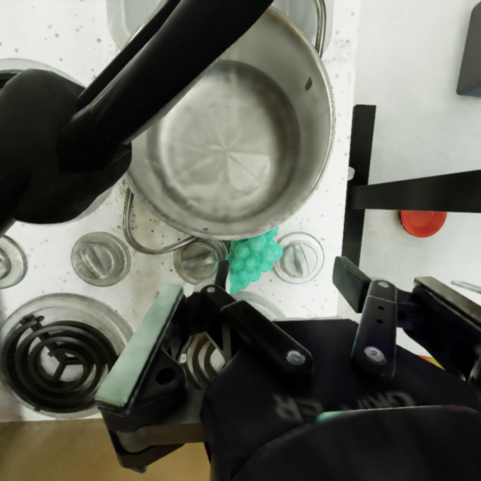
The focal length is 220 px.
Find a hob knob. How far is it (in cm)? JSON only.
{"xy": [294, 258], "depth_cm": 20.9}
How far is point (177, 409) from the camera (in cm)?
6.7
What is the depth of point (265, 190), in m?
0.191
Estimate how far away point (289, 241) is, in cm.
21.4
